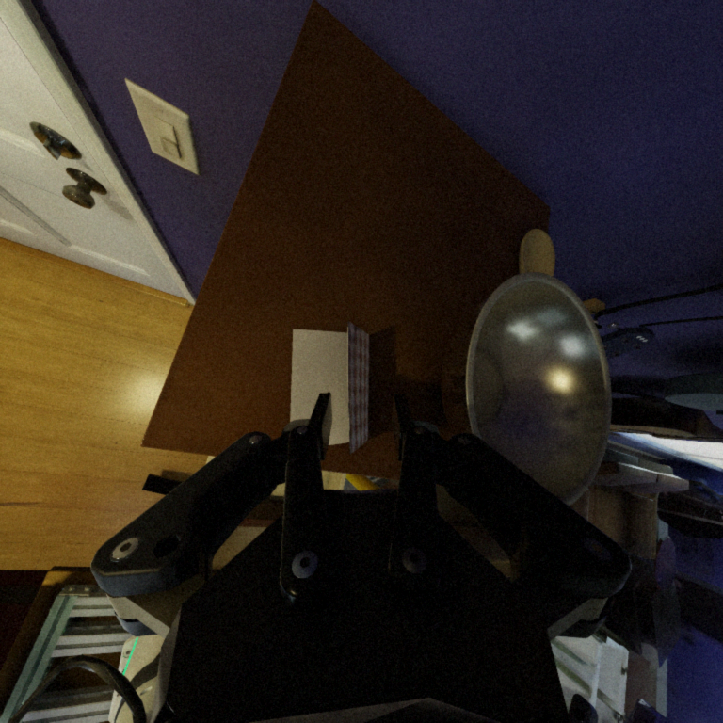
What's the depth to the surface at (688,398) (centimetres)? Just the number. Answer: 66
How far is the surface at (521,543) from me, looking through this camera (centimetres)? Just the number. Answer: 8
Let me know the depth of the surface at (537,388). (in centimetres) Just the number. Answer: 30
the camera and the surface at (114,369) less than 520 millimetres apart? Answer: no
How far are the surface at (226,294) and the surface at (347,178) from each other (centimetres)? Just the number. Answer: 15
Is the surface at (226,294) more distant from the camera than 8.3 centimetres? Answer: yes
